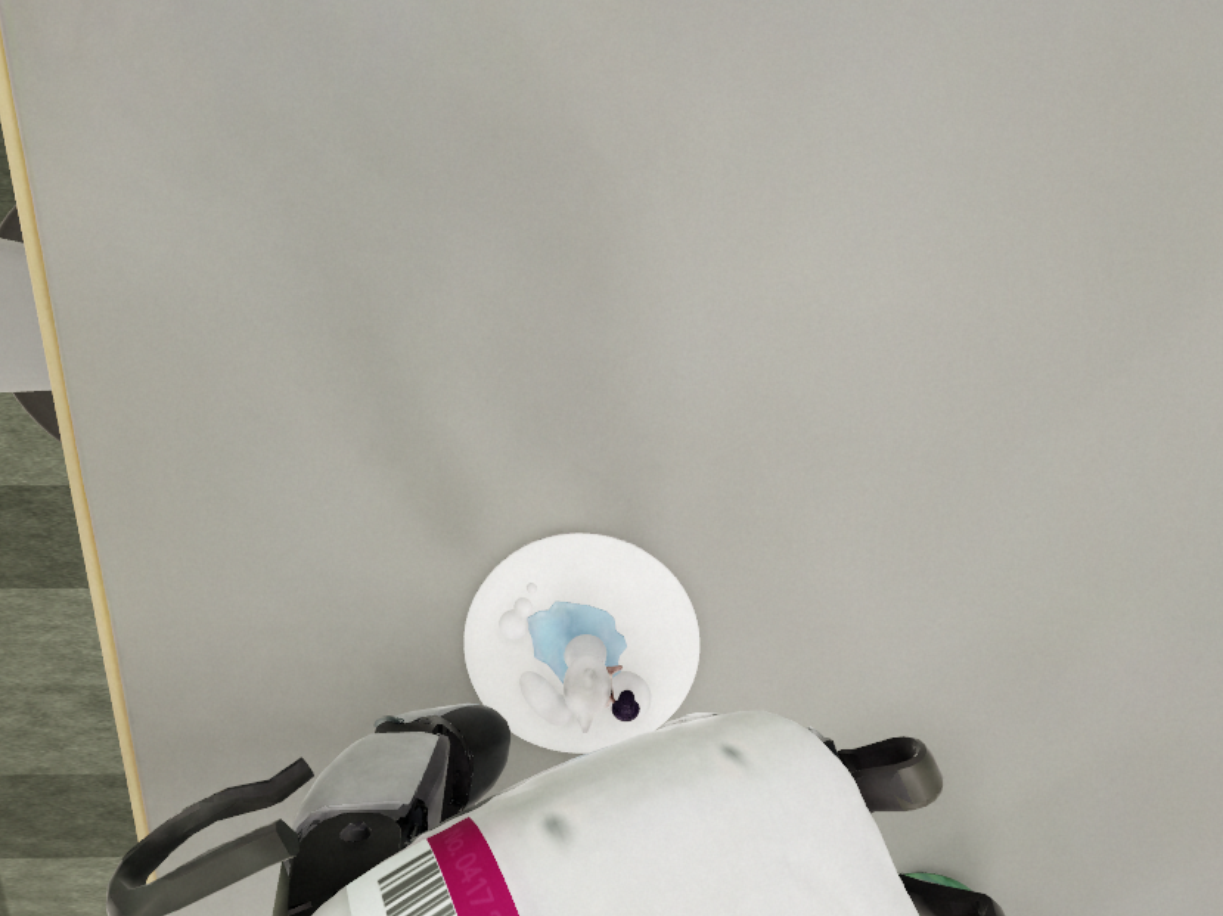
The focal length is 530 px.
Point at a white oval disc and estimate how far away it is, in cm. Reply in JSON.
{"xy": [534, 620], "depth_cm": 23.6}
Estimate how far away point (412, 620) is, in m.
0.241
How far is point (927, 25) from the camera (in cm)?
20.0
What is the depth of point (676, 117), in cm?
20.4
